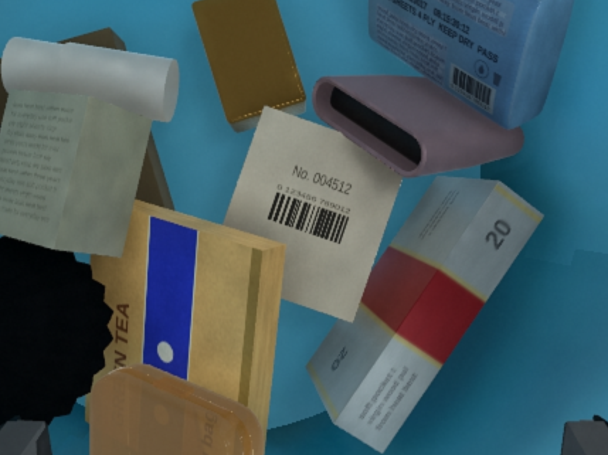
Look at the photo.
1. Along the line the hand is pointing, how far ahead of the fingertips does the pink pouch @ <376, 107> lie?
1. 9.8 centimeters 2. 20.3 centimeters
1
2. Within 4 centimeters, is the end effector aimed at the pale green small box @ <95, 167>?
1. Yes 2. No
2
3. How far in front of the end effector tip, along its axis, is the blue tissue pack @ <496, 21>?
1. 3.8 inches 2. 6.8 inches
1
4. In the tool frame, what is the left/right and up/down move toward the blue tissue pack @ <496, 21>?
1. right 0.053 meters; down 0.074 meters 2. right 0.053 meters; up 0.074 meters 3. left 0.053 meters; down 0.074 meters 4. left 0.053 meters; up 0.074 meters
2
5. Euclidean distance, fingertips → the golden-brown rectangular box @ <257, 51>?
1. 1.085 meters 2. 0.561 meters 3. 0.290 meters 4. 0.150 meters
4
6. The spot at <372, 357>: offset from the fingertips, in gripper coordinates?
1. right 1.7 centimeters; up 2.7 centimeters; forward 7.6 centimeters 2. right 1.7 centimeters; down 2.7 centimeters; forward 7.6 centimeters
2
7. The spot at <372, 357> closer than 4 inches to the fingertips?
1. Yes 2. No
1
